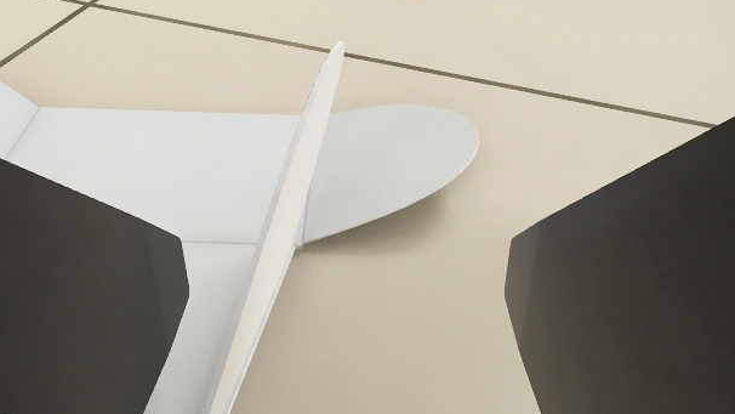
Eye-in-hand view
<question>Is it more than 48 millimeters from the camera to the spot at pixel <559, 333>? (yes/no)</question>
<answer>Yes</answer>
<question>Is distance camera to the spot at pixel <558, 230> smaller than 50 millimeters? (yes/no)</question>
<answer>No</answer>
<question>If I'm looking through this camera, how far away is the spot at pixel <85, 387>, in mm? Just the number.</question>
<answer>75</answer>
<question>Is the spot at pixel <454, 142> in excess of 410 millimeters from the lens? (yes/no)</question>
<answer>No</answer>
